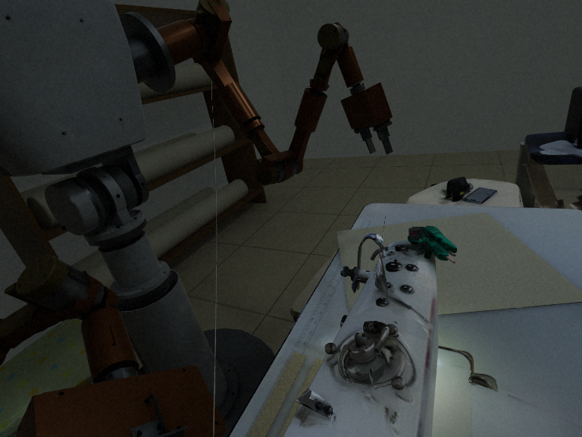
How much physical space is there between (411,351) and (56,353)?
3.990 ft

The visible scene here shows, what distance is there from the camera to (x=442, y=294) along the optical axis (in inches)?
22.70

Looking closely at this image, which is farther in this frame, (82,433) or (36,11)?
(36,11)

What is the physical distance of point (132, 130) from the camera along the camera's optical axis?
61.8 centimetres

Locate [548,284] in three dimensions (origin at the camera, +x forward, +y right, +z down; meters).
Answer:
(0.553, 0.462, 0.118)

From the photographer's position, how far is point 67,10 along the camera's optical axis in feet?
1.650

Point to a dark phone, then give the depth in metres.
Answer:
[478, 193], 1.226 metres

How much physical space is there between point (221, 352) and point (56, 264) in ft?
2.794

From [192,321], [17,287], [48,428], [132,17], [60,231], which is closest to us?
[48,428]

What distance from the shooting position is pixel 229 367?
3.285 ft

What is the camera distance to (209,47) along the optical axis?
817 mm

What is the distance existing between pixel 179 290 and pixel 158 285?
0.061 m

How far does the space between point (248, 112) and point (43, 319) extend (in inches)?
25.22

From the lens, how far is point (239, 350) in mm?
1072

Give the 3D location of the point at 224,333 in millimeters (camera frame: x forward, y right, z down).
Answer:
(1155, -249, 431)

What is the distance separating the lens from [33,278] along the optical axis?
1.079 ft

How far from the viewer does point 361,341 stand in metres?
0.225

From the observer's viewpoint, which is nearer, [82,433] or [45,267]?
[82,433]
